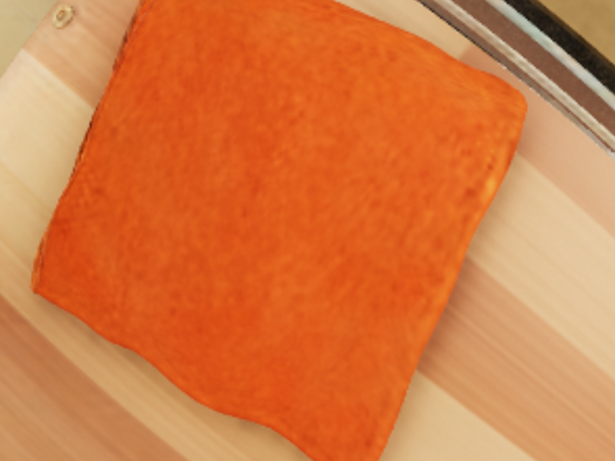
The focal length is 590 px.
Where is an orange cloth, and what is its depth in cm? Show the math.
Location: (269, 184)
Opposite edges: (186, 394), (356, 10)
Span in pixels = sqrt((356 - 186)^2 + (394 - 10)^2) = 420 px
Actual span ≈ 10.7 cm
Distance = focal length * actual span / span in pixels = 590 * 10.7 / 420 = 15.0 cm
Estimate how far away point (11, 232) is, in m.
0.147
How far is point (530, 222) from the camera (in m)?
0.151
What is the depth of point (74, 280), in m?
0.143
